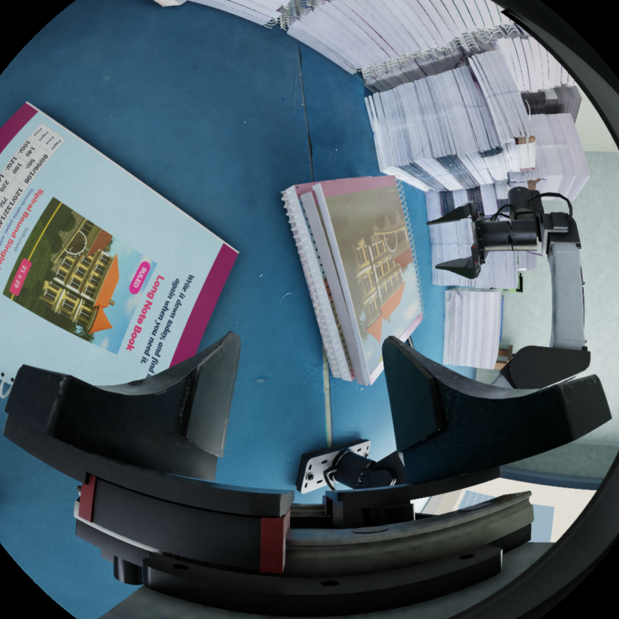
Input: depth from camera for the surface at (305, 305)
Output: From where the picture was taken, the surface at (305, 305) is about 37.9 cm away.
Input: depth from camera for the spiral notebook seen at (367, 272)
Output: From where the picture was taken, the spiral notebook seen at (367, 272) is about 36.4 cm away.
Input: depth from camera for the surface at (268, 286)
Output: From where the picture was taken, the surface at (268, 286) is about 33.0 cm away.
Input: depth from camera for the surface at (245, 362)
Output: From where the picture was taken, the surface at (245, 362) is about 30.9 cm away.
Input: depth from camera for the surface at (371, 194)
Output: From where the picture was taken, the surface at (371, 194) is about 36.7 cm away.
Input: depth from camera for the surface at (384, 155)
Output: From where the picture was taken, the surface at (384, 155) is about 51.5 cm away.
